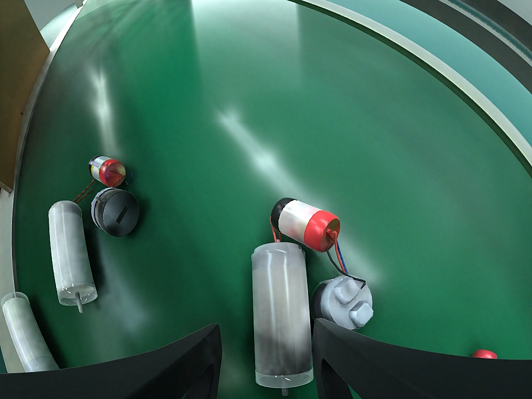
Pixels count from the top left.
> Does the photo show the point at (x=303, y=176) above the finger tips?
yes
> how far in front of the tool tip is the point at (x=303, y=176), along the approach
approximately 5.2 cm
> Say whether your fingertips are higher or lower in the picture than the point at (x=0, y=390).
higher
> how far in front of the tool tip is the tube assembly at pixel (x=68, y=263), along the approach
approximately 0.7 cm
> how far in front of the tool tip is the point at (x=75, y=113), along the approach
approximately 9.5 cm
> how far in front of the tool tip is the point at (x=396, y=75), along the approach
approximately 11.1 cm
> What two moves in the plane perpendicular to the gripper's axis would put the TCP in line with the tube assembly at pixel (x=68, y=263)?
left: 8.9 cm and up: 1.8 cm
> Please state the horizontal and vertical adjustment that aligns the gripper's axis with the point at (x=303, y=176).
right: 1.9 cm and up: 5.6 cm
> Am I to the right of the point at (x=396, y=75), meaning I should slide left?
no
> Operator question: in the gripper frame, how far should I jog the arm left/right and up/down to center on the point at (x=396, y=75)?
right: 12.0 cm and up: 15.4 cm
